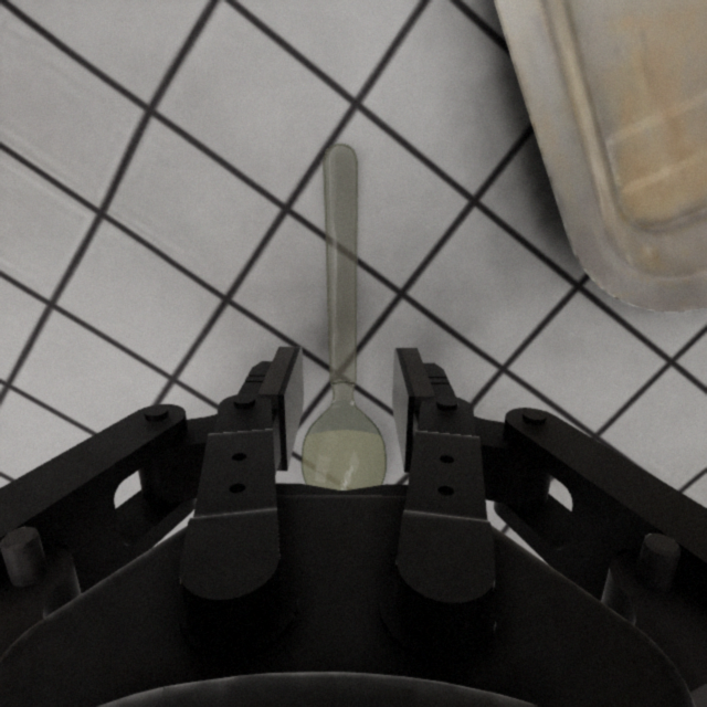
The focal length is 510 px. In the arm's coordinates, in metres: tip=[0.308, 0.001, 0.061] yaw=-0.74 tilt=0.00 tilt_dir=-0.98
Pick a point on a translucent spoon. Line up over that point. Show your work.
Translucent spoon: at (341, 460)
Where the gripper would land: (348, 358)
Offset right in the image ≈ -0.003 m
Offset up in the image ≈ -0.044 m
Image right, in the arm's axes = (cos(yaw), sin(yaw)) = (cos(-0.74), sin(-0.74)) = (0.738, -0.674)
Image up, in the arm's axes = (-sin(yaw), cos(yaw)) = (0.674, 0.738)
Move = offset right * image right + offset up * image up = -0.003 * (0.738, -0.674) + (-0.044) * (0.674, 0.738) = (-0.032, -0.030) m
Target = tip + move = (0.308, 0.001) + (-0.032, -0.030) = (0.276, -0.029) m
Length of the move = sqrt((-0.032)^2 + (-0.030)^2) = 0.044 m
Lined up before moving (within 0.02 m)? 0.044 >= 0.02, so no
